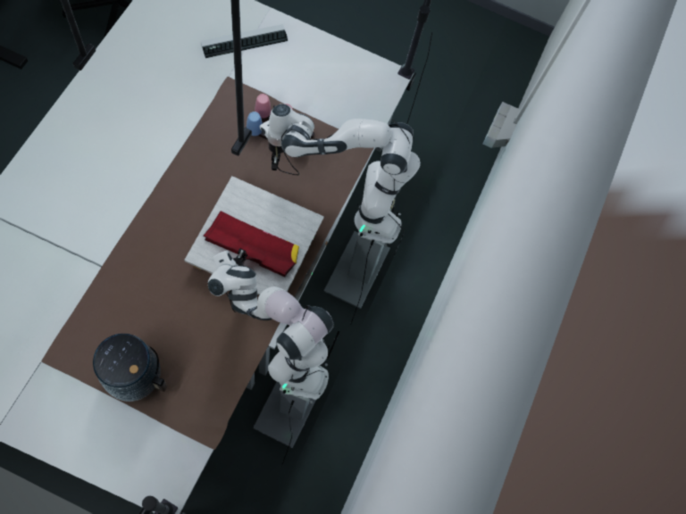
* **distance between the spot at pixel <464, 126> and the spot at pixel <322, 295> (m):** 1.42
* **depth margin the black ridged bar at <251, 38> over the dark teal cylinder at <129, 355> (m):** 0.88
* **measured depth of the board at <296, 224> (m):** 3.30
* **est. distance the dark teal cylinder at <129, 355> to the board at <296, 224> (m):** 0.91
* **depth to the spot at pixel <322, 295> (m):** 4.10
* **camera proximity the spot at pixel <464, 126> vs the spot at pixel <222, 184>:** spot at pixel <222, 184>
